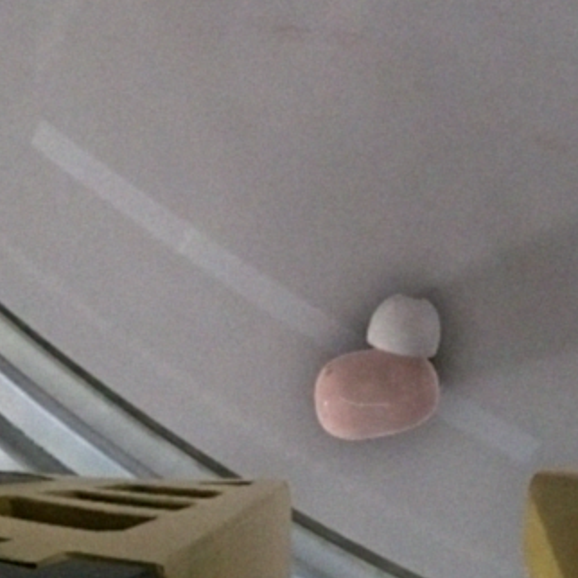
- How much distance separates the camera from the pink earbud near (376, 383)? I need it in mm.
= 105
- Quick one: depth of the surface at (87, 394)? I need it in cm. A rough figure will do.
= 14
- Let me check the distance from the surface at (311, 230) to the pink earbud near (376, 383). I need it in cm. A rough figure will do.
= 3
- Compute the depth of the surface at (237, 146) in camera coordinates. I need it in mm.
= 115
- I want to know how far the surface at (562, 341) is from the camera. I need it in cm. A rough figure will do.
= 11
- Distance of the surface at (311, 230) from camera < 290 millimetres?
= yes
